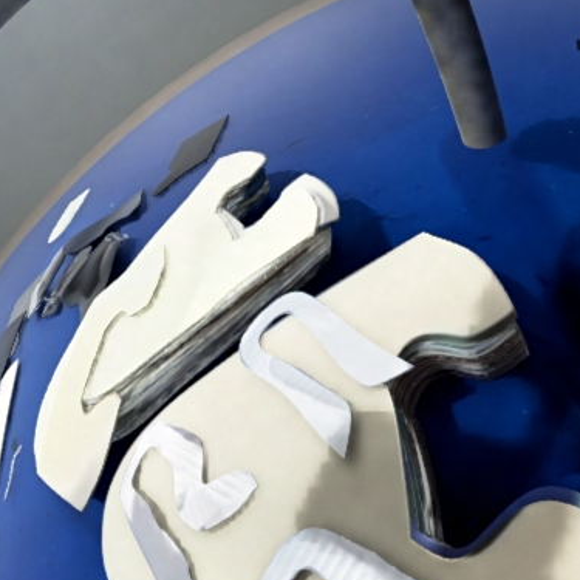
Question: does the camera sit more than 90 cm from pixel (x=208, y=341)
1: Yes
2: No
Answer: 2

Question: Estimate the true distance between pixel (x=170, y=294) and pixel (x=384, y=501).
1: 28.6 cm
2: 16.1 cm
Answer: 1

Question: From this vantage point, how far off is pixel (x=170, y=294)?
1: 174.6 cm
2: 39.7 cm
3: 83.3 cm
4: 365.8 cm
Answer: 2

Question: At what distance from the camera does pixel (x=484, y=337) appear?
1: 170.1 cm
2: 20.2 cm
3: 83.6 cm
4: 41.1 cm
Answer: 2

